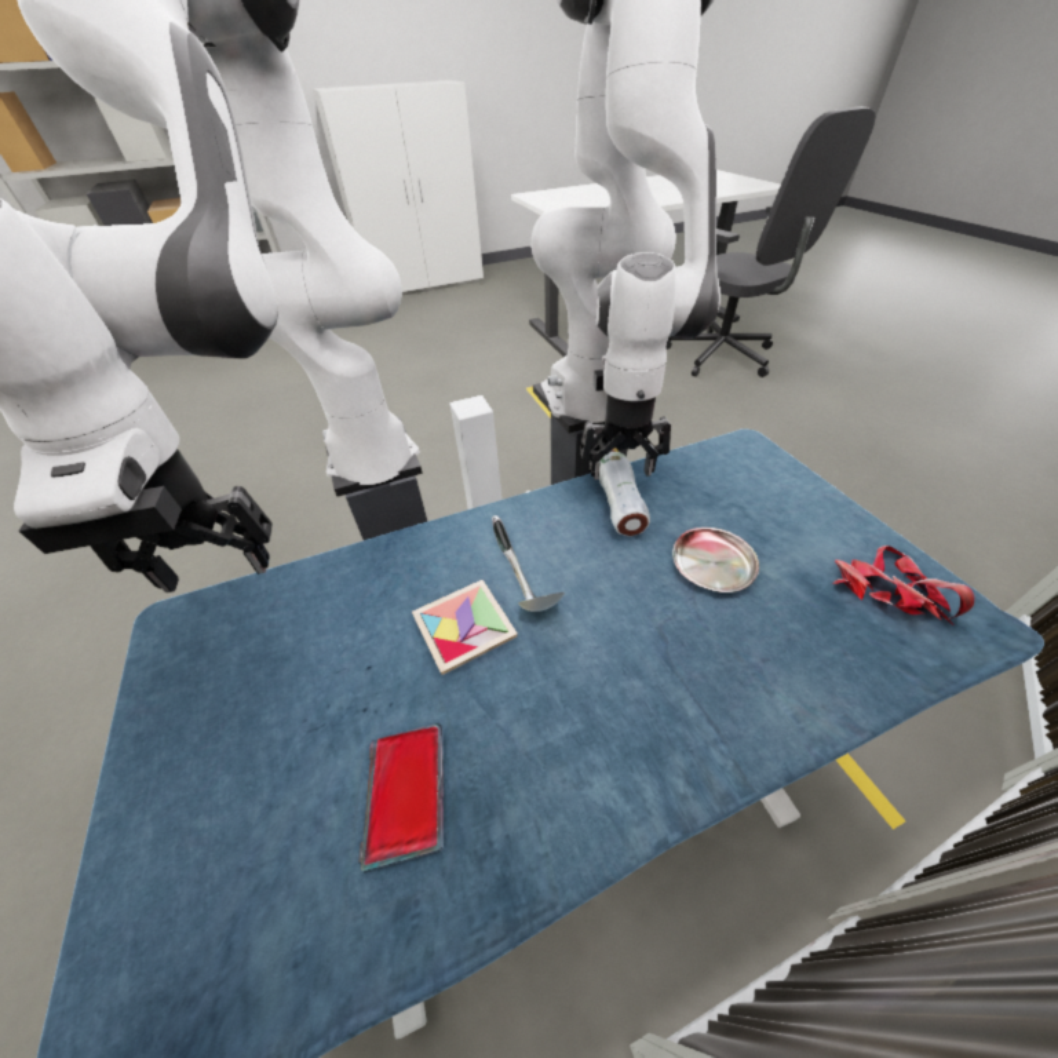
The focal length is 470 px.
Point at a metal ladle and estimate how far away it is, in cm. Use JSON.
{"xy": [499, 528], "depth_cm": 82.7}
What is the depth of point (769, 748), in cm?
56.2
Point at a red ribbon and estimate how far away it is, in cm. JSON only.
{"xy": [908, 604], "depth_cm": 66.5}
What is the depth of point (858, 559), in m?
0.760
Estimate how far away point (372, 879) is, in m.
0.486
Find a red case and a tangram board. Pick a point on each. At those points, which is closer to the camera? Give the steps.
Red case: at (401, 776), depth ≈ 54.7 cm
Tangram board: at (489, 639), depth ≈ 67.8 cm
Compare the depths: 54.7 < 67.8
Closer: red case
